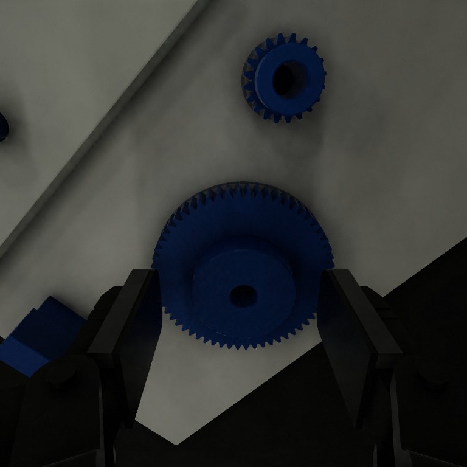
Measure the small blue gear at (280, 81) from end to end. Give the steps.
Actual size ≈ 2.1 cm
Opposite edges: (258, 111), (309, 46)
Apparent size = √((309 - 258)² + (111 - 46)²) = 83 px
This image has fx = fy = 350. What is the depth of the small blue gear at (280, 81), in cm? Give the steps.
Distance from the camera = focal length × actual size / apparent size = 350 × 2.1 / 83 = 8.9 cm
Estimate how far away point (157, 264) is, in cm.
11.6
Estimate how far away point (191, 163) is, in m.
0.112
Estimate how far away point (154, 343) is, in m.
0.100
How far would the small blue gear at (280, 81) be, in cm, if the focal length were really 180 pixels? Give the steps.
Distance from the camera = focal length × actual size / apparent size = 180 × 2.1 / 83 = 4.6 cm
